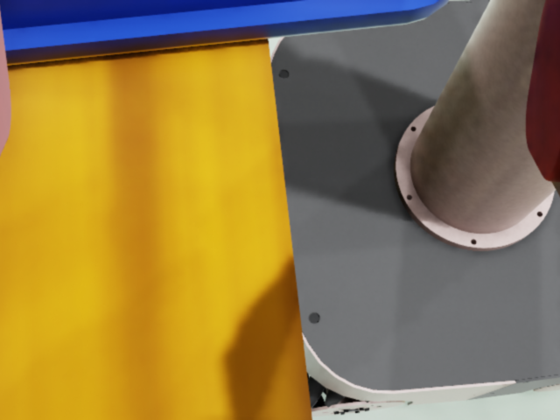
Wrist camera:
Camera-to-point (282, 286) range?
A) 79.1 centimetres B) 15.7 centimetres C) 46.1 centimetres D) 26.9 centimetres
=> B
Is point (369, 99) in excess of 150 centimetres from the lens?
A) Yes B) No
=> B
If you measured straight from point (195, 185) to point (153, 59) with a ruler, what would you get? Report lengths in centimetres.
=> 3.3 centimetres.
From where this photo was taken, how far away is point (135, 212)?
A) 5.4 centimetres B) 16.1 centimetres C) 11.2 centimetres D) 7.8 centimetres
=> B
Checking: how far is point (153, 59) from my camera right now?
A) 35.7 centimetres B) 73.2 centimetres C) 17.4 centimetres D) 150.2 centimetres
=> C
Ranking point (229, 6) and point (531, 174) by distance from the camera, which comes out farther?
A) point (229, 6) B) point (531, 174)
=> B
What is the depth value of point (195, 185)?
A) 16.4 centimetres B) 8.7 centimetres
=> A
